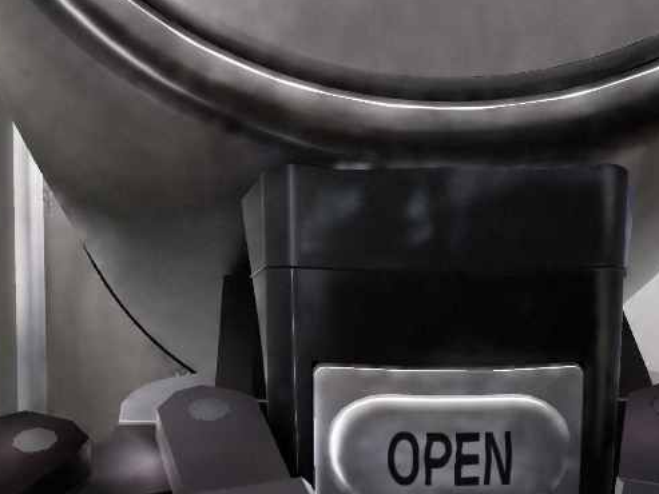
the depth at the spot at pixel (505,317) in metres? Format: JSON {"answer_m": 0.168}
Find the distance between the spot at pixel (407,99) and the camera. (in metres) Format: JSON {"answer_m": 0.167}
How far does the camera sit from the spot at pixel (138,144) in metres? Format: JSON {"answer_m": 0.182}
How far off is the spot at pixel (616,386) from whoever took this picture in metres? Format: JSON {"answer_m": 0.176}
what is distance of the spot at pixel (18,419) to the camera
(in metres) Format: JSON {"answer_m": 0.174}
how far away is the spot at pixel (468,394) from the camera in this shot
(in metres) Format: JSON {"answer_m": 0.168}
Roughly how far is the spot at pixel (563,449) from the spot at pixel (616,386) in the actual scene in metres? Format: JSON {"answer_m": 0.011}
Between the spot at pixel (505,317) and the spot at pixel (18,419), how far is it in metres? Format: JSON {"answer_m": 0.055}
